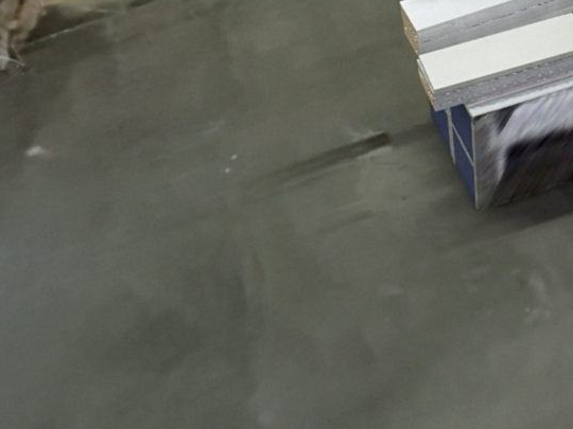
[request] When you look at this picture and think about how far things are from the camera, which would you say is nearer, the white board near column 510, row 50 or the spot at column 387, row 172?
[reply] The white board near column 510, row 50 is closest.
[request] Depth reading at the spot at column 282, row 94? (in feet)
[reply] Roughly 7.4 feet from the viewpoint.
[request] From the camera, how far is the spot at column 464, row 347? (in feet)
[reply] It's 5.1 feet away.
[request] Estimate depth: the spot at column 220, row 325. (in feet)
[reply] Close to 5.9 feet.
